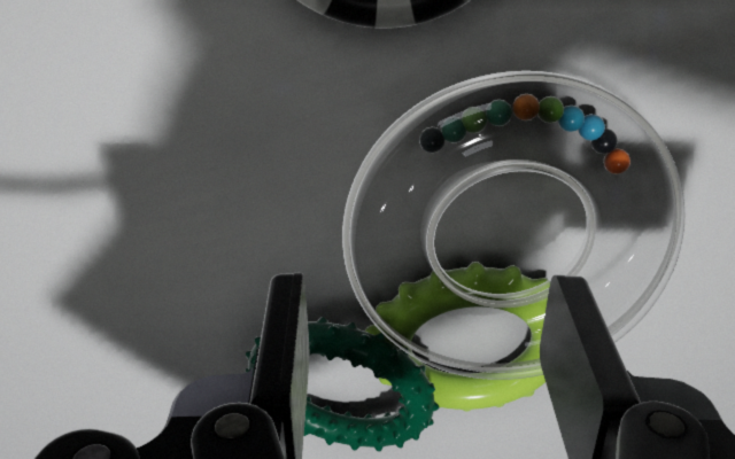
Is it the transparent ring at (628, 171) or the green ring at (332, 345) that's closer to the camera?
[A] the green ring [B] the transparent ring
[B] the transparent ring
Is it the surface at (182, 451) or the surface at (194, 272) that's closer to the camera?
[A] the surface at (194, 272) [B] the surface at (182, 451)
[B] the surface at (182, 451)
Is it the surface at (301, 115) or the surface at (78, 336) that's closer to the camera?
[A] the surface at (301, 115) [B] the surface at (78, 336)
[A] the surface at (301, 115)
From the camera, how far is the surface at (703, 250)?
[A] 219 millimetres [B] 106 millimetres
[A] 219 millimetres
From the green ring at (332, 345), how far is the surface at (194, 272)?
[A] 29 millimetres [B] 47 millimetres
[B] 47 millimetres
